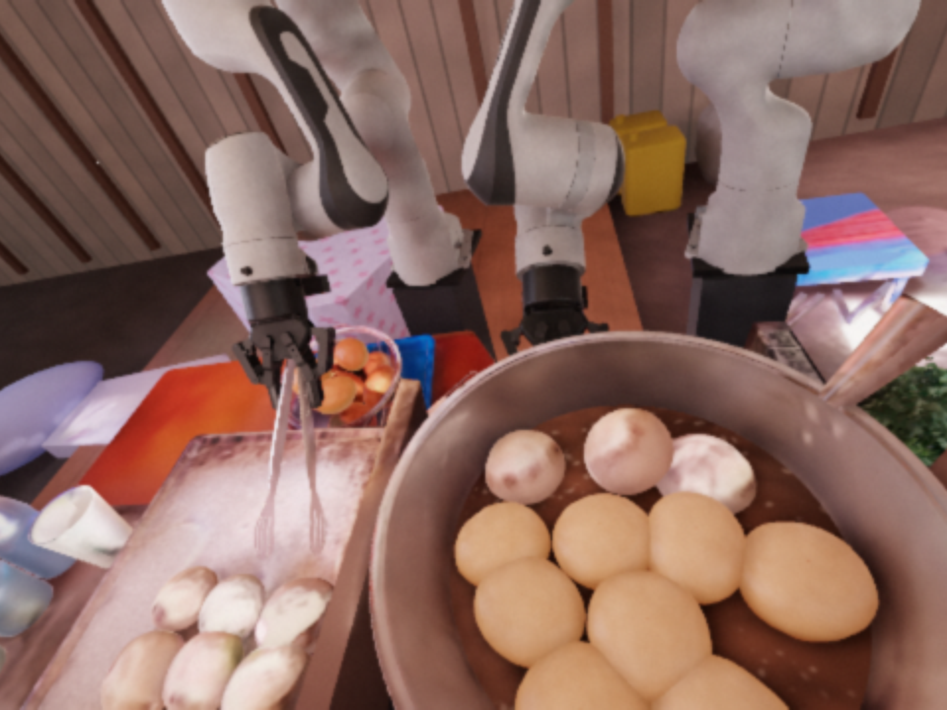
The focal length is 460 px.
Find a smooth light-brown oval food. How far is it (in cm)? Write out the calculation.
Position in the image: (790, 567)
Edges: (801, 640), (818, 528)
Size in the image = √((818 − 801)² + (640 − 528)²) = 113 px
Physical size ≈ 7.1 cm
Distance = focal length × physical size / size in the image = 460 × 7.1 / 113 = 28.9 cm
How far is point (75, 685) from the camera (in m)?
0.52
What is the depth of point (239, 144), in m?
0.54
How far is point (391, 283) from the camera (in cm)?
101.2
